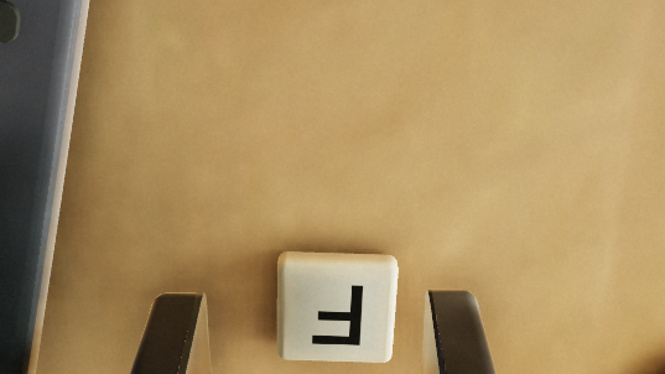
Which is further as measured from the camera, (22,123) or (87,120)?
(87,120)

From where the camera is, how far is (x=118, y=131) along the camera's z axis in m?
0.125

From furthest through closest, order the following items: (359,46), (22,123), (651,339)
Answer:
1. (651,339)
2. (359,46)
3. (22,123)

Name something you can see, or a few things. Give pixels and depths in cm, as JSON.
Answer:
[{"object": "letter tile", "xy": [326, 299], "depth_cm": 13.1}]

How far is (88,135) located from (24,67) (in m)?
0.029

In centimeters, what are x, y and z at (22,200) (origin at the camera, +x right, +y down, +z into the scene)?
(-3.8, 0.2, 10.2)

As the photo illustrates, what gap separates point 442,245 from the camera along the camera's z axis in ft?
0.434

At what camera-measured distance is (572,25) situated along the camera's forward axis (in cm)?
11.8

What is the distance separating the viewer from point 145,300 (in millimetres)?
137

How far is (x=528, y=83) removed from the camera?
0.398ft

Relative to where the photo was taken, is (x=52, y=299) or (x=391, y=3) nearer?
(x=391, y=3)

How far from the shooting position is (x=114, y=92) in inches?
4.80

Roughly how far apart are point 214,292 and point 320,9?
4.9cm

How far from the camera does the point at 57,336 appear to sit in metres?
0.140

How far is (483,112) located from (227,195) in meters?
0.041

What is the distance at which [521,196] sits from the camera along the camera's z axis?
0.129 meters

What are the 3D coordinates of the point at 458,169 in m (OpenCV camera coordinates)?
(0.019, -0.003, 0.127)

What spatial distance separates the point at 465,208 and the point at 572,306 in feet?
0.084
